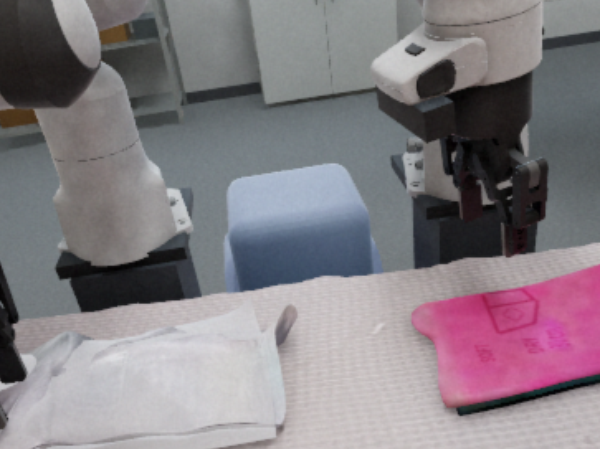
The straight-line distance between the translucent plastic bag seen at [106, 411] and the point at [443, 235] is 19.9 inches.
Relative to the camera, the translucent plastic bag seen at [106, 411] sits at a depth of 19.2 inches.
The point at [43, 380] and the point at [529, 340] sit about 17.6 inches from each other.
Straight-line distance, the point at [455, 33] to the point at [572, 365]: 11.9 inches.
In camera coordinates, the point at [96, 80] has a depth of 28.1 inches.
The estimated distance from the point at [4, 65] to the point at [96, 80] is 12.3 inches.
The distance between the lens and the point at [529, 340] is 21.6 inches.
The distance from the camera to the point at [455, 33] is 17.5 inches.
